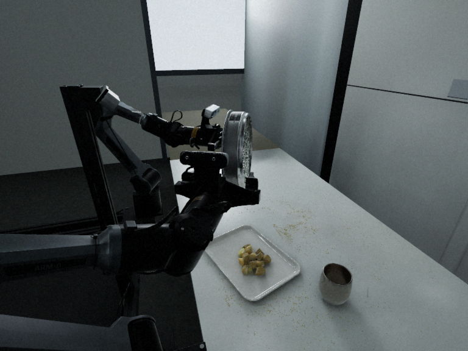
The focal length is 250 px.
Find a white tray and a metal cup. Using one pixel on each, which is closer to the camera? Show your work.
White tray: at (235, 239), depth ≈ 82.2 cm
Metal cup: at (339, 276), depth ≈ 63.7 cm
Compare the depths: 63.7 < 82.2
Closer: metal cup
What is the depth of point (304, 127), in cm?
202.9
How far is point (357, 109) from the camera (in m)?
1.491
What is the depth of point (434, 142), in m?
1.105
